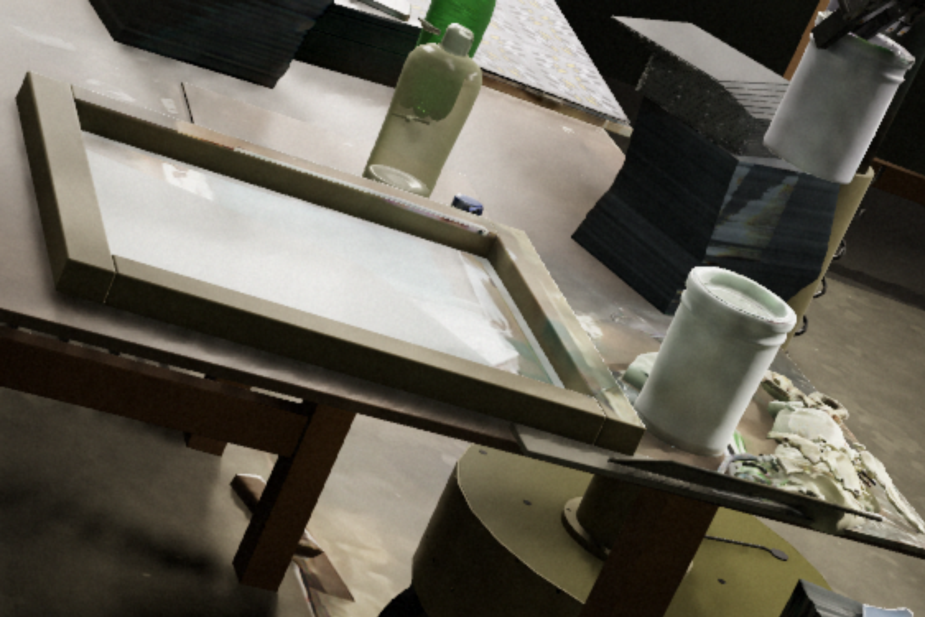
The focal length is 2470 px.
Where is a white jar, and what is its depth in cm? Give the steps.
Position in the image: (708, 359)
Edge pixels: (668, 445), (736, 309)
Size in the image = sqrt((736 - 668)**2 + (445 - 309)**2) = 152 px
True size ~ 15.3 cm
Distance from the camera = focal length * true size / size in the image = 2470 * 15.3 / 152 = 248.6 cm
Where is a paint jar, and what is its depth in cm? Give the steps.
Position in the image: (858, 94)
Edge pixels: (793, 76), (880, 123)
Size in the image = sqrt((880 - 793)**2 + (123 - 76)**2) = 99 px
True size ~ 10.3 cm
Distance from the camera = focal length * true size / size in the image = 2470 * 10.3 / 99 = 257.0 cm
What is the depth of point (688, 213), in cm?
276.9
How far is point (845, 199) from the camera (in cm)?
310.2
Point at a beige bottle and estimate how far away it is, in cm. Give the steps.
Position in the image: (417, 137)
Edge pixels: (390, 105), (460, 132)
Size in the image = sqrt((460 - 390)**2 + (132 - 105)**2) = 75 px
True size ~ 8.0 cm
Distance from the camera = focal length * true size / size in the image = 2470 * 8.0 / 75 = 263.5 cm
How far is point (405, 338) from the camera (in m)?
2.31
